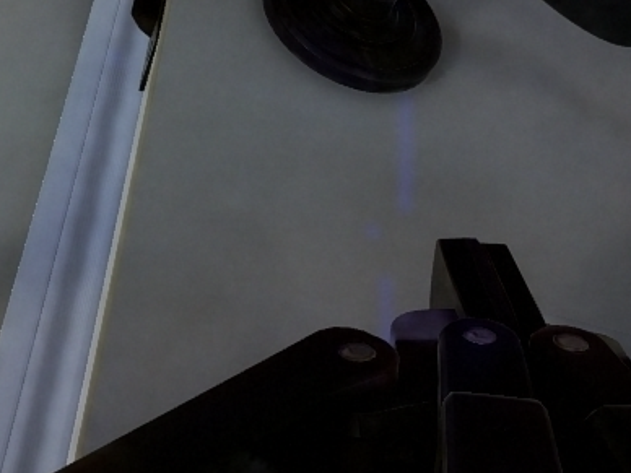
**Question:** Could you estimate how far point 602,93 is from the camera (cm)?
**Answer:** about 32.8 centimeters

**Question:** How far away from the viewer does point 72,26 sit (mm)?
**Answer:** about 634 millimeters

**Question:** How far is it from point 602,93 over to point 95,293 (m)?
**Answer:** about 0.302 meters

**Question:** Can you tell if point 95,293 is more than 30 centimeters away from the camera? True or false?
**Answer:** true

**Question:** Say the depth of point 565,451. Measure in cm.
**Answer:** about 11.3 centimeters

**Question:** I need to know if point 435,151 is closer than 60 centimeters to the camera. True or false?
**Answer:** true

